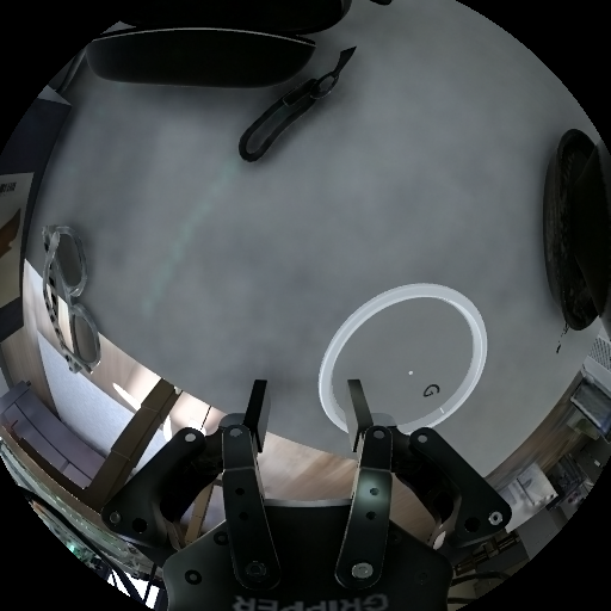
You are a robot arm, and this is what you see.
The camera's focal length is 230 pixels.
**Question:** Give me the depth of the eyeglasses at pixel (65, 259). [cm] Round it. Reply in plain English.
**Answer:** In this image, the depth of the eyeglasses at pixel (65, 259) is roughly 11 cm.

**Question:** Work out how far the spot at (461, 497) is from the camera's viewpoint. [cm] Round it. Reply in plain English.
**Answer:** The estimated depth of the spot at (461, 497) from the camera is 5 cm.

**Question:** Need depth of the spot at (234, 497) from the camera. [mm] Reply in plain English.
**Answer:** The distance from the camera to the spot at (234, 497) is 52 mm.

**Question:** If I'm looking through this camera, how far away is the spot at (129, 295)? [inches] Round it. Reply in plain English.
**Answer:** In this image, the depth of the spot at (129, 295) is roughly 5 in.

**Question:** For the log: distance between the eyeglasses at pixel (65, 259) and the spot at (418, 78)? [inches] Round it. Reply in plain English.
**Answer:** The actual distance between the eyeglasses at pixel (65, 259) and the spot at (418, 78) is close to 10 in.

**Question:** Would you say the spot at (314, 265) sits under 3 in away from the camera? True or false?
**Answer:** false

